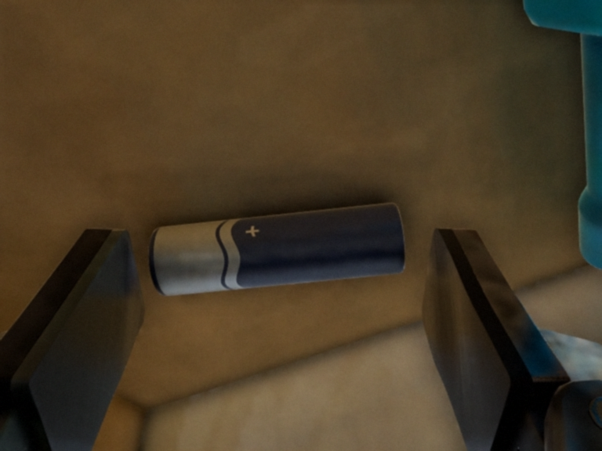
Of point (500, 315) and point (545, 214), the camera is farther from point (545, 214).
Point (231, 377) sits fifteen centimetres from the camera.
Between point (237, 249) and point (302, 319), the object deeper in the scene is point (302, 319).
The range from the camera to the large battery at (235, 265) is nine centimetres.
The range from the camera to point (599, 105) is seven centimetres.
